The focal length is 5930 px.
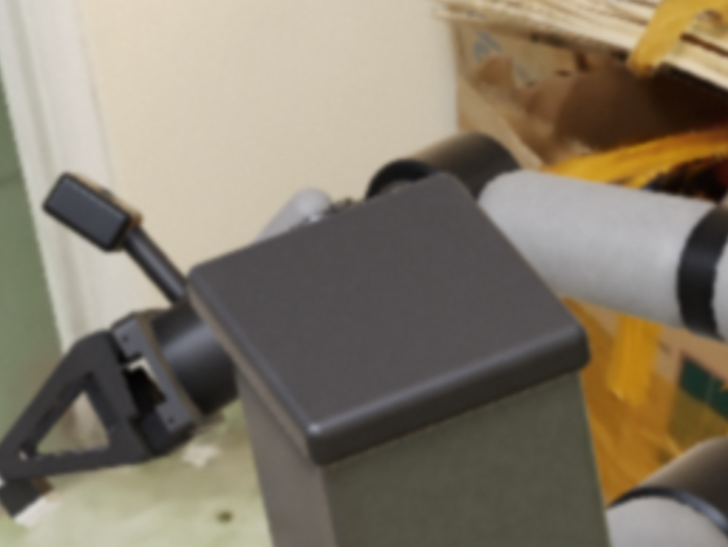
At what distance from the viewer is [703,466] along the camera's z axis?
2475 millimetres

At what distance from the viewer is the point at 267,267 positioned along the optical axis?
2164 millimetres

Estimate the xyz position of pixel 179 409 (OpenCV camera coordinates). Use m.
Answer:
(-0.089, 0.066, 2.859)

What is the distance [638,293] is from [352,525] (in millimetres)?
675

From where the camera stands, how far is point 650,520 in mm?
2438

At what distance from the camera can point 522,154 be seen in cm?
373.5

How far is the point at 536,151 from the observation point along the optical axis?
384.8 centimetres

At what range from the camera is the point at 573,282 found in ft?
9.144

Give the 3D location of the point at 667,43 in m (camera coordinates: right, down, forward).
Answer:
(0.192, -0.145, 3.758)

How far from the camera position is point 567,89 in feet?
12.589

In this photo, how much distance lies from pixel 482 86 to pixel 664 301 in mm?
1085

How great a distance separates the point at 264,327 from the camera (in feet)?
6.996

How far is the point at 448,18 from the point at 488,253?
1.736m

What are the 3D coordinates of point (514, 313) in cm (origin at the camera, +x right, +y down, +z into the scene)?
(5.3, 1.4, 211.3)

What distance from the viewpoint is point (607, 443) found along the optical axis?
145.02 inches
